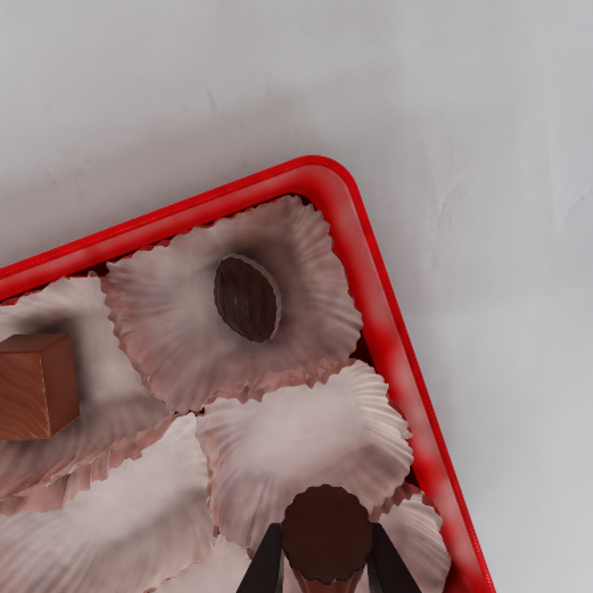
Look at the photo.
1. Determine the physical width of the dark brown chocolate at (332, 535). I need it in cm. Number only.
2.4
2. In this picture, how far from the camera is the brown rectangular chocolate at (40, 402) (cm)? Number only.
10.9
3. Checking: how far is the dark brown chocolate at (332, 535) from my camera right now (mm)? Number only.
85
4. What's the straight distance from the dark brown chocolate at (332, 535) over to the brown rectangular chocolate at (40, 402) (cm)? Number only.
10.6
